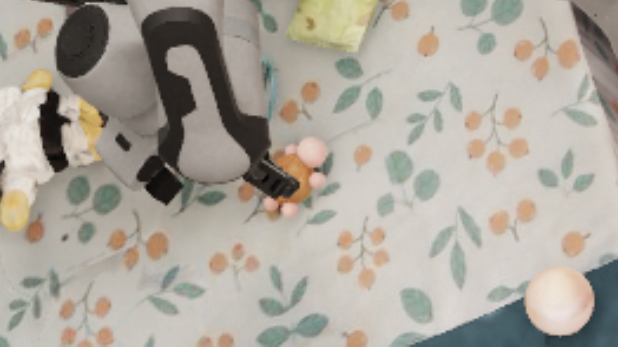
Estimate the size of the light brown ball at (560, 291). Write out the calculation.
Physical size ≈ 6.2 cm
Edges: (560, 266), (560, 335)
Size in the image = 335 − 266 = 69 px
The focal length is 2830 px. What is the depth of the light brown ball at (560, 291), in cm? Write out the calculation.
Distance = focal length × physical size ÷ size in the image = 2830 × 6.2 ÷ 69 = 254.3 cm
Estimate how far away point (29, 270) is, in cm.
297.0
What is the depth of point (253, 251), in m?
2.834
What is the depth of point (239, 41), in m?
2.514
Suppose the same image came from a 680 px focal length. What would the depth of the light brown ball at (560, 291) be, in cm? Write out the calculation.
Distance = focal length × physical size ÷ size in the image = 680 × 6.2 ÷ 69 = 61.1 cm
